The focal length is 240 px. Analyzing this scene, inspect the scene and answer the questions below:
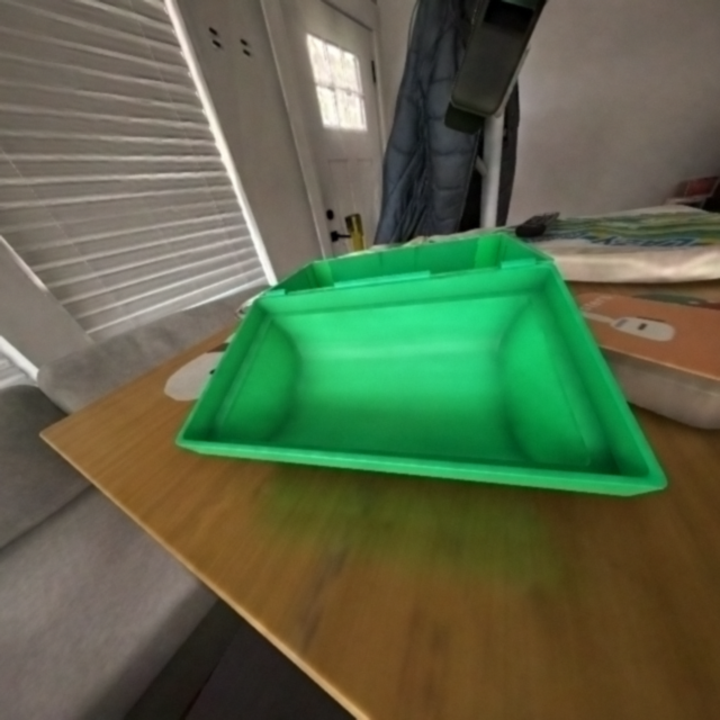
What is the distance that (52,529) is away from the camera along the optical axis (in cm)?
69.0

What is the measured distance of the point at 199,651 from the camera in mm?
602

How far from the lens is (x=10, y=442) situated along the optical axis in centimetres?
65.7

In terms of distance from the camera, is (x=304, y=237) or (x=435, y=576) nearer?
(x=435, y=576)

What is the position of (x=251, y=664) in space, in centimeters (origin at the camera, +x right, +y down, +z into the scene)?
(-18.6, 52.0, 41.4)

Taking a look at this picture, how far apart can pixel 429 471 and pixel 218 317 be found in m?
1.181

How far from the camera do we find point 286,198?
1.411 m

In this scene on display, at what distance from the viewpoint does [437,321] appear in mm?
115

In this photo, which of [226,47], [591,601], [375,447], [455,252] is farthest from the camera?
[226,47]

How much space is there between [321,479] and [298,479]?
0.033 feet

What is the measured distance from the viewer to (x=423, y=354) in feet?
0.404

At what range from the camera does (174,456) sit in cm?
12.8

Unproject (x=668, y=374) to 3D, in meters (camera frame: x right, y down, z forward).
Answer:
(0.114, 0.005, 0.089)

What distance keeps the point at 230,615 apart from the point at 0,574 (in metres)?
0.575

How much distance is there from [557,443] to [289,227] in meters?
1.689

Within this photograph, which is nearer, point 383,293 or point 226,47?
point 383,293

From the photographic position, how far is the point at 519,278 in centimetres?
9.6
